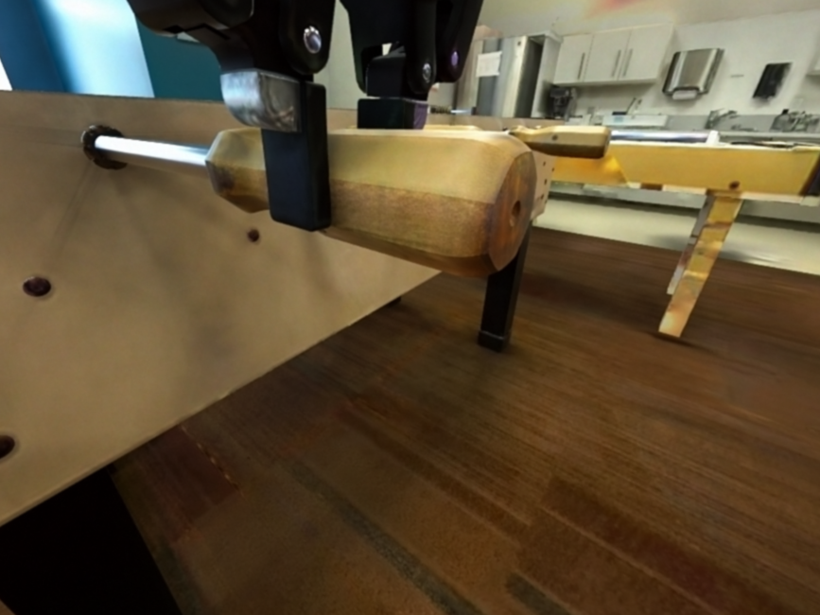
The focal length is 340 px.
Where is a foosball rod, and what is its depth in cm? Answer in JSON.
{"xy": [474, 230], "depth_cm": 7.6}
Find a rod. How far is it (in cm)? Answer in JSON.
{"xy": [675, 136], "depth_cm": 70.5}
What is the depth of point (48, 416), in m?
0.27
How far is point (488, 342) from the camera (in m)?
1.43
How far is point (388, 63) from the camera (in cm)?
11.3
